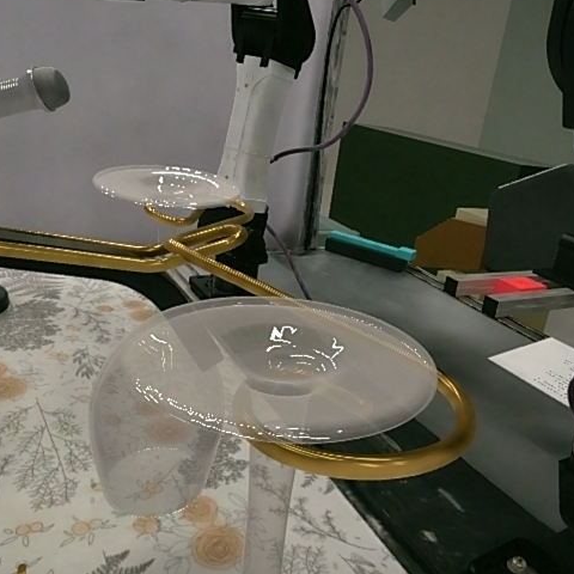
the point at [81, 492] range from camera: 457 mm
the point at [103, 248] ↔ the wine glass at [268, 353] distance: 95 mm
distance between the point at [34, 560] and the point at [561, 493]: 341 mm
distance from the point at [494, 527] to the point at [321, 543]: 151 mm
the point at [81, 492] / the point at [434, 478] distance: 299 mm
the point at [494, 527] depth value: 459 mm
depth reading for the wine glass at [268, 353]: 128 mm
